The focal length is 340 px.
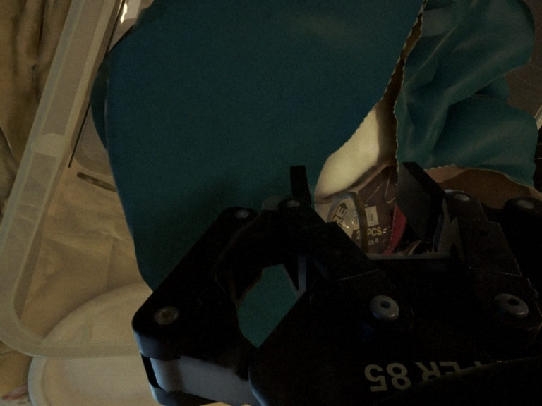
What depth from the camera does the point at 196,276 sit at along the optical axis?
90mm

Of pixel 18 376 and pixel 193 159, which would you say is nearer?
pixel 193 159

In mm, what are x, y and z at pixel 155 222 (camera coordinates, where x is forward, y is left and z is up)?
(204, 68, -11)

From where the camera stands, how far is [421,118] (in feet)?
0.818

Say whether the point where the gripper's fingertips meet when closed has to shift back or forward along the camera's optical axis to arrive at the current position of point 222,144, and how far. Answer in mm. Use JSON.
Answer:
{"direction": "forward", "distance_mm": 19}

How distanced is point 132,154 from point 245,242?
0.357 feet

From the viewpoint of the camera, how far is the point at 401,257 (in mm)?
99

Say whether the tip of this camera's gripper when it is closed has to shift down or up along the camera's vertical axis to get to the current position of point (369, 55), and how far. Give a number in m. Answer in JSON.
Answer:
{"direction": "up", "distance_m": 0.061}

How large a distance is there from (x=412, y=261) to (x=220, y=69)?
4.87 inches

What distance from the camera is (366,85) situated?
177 millimetres

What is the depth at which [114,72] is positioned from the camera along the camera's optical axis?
0.167 metres

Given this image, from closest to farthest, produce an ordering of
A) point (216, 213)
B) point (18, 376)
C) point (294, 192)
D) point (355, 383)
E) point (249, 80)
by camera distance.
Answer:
point (355, 383) < point (294, 192) < point (249, 80) < point (216, 213) < point (18, 376)

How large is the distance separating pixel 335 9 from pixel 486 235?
11.7 cm

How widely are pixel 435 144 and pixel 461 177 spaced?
0.185 ft

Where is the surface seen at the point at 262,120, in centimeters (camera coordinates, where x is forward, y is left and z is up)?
(18.4, 0.4, 4.4)

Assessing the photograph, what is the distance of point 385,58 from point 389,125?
0.299ft

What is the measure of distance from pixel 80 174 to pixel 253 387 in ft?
1.148

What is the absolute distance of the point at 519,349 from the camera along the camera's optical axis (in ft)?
0.225

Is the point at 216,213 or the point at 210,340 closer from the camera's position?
the point at 210,340

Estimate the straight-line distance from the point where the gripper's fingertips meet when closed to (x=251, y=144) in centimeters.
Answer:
5.9

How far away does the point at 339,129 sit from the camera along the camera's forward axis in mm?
203

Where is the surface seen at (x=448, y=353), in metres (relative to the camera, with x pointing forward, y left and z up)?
(0.069, -0.036, -0.030)

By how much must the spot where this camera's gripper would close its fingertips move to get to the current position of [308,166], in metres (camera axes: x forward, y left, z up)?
(0.059, 0.014, 0.014)

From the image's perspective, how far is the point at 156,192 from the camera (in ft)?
0.650

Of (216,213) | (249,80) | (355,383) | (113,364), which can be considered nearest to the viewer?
(355,383)

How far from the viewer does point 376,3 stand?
6.06 inches

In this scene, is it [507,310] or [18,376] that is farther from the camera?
[18,376]
